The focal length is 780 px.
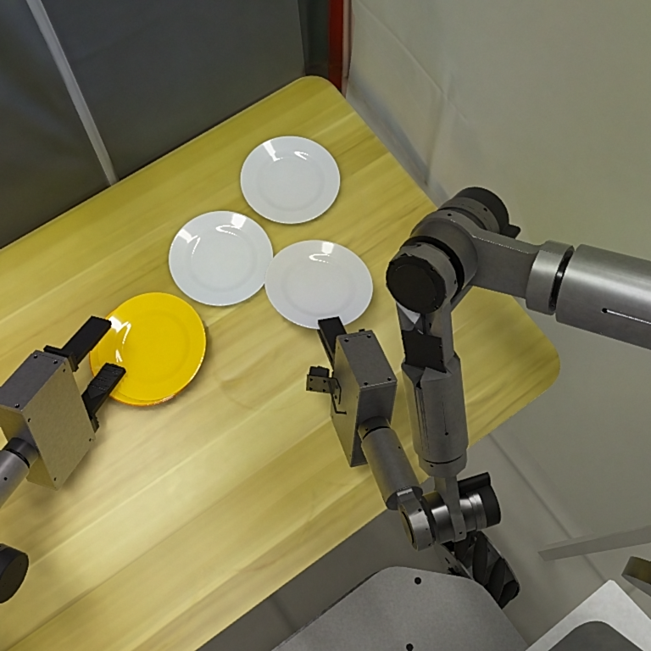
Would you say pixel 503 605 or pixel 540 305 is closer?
pixel 540 305

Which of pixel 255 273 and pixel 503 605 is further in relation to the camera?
pixel 503 605

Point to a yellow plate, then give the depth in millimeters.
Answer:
(141, 336), 1032 millimeters

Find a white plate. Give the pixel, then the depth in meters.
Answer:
[311, 290], 1.038 meters

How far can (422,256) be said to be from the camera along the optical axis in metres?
0.63

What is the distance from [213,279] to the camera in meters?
1.08

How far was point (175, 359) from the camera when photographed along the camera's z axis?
101.9 cm

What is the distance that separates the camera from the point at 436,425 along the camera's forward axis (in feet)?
2.30

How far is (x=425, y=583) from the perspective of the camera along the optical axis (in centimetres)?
136.5

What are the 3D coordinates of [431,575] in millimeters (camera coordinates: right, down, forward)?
(186, 440, 1370)

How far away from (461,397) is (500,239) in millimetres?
148

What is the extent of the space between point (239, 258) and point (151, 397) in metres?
0.23

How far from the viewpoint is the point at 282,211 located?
1117 mm

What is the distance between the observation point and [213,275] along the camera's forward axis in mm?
1083

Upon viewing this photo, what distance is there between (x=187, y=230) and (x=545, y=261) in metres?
0.61

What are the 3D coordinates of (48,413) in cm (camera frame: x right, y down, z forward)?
(-30.5, 9.7, 85.9)

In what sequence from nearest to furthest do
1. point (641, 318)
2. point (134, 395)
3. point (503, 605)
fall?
point (641, 318)
point (134, 395)
point (503, 605)

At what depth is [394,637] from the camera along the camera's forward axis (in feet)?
4.38

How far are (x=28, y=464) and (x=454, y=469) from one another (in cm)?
46.3
